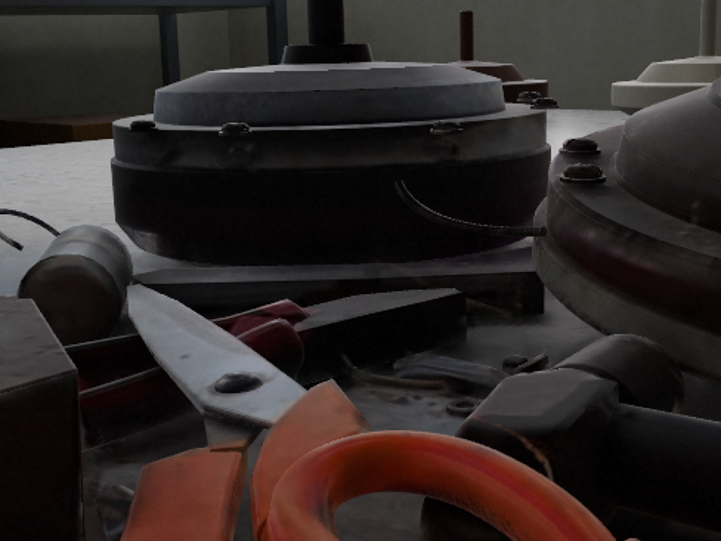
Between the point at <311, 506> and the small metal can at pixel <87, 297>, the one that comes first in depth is the point at <311, 506>.
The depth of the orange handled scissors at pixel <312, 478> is 0.17 meters.
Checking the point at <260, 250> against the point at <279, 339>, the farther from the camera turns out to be the point at <260, 250>.
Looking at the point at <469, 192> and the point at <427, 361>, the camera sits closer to the point at <427, 361>.
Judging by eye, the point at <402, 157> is 0.40 meters from the camera.
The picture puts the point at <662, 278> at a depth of 0.25 meters.
